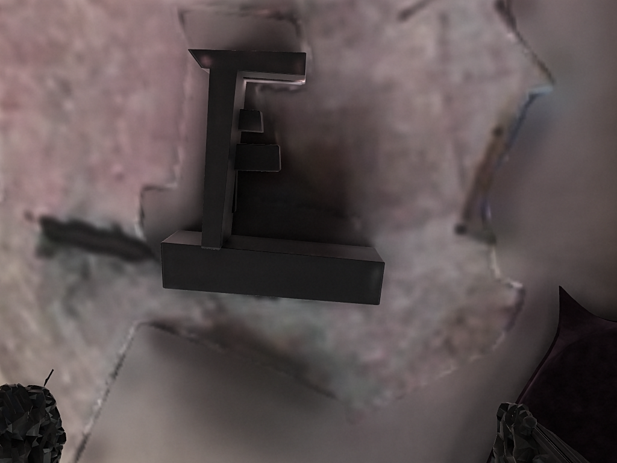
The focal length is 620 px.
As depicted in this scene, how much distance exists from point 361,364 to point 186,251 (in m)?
0.052

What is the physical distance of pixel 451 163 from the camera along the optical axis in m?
0.143

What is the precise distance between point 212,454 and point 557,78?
0.393ft

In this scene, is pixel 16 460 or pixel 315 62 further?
pixel 315 62

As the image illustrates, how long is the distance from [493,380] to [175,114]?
0.320ft

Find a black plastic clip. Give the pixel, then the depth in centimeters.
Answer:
[298,275], 12.8 centimeters

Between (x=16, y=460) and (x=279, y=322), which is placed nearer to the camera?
(x=16, y=460)

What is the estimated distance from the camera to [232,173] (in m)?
0.133

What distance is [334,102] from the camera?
0.140 meters

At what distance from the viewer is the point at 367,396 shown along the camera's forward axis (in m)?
0.151

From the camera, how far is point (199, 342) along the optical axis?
0.487 ft

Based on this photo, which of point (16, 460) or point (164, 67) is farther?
point (164, 67)

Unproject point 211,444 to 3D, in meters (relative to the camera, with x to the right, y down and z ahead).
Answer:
(-0.024, 0.052, 0.152)

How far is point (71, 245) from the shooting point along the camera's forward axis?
14.5 centimetres

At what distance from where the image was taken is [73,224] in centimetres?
14.4

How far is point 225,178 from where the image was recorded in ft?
0.403

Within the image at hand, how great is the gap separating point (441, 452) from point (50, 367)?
0.097 meters

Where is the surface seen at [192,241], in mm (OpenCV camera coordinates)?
(-24, 2, 131)
